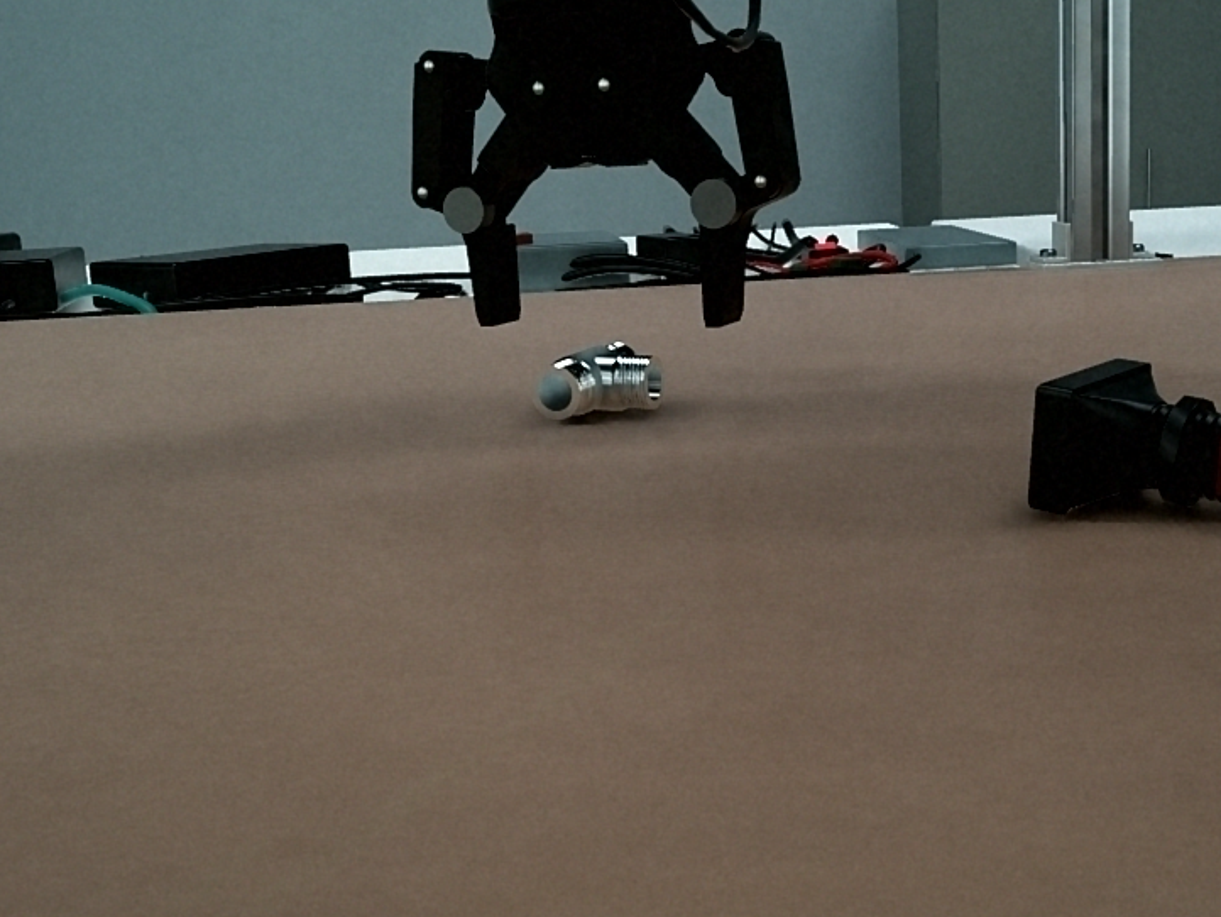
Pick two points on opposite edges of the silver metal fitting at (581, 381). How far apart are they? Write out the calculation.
Physical size ≈ 5.2 cm
Edges: (531, 387), (664, 373)
Apparent size = √((664 - 531)² + (387 - 373)²) = 134 px
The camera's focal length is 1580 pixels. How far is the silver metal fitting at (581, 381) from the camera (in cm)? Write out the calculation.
Depth = focal length · physical size / apparent size = 1580 · 5.2 / 134 = 61.3 cm
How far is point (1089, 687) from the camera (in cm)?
29.7
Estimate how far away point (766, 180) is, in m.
0.56
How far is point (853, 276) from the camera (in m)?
1.08
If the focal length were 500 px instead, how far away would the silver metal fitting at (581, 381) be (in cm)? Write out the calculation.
Depth = focal length · physical size / apparent size = 500 · 5.2 / 134 = 19.4 cm
